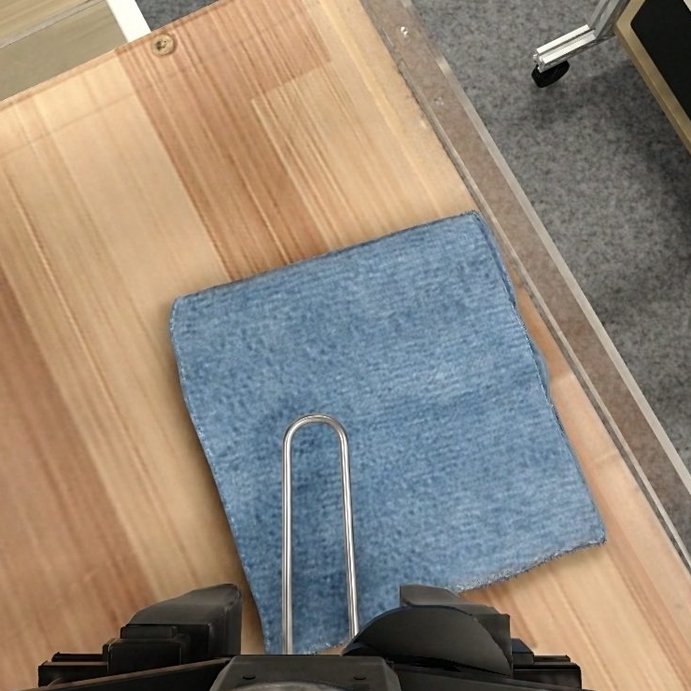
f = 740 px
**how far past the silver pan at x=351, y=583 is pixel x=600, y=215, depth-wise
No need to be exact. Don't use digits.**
Twenty-six inches

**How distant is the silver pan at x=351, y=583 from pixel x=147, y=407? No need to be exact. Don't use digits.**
Three inches

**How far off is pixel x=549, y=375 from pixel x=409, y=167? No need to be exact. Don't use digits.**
Three inches

